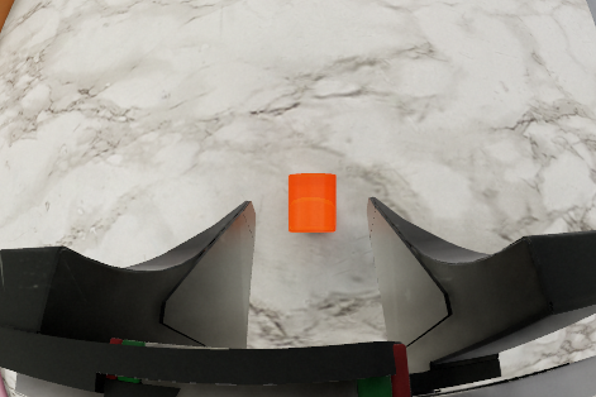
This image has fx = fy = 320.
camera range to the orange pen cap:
7 inches.
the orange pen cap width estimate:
1 inch.
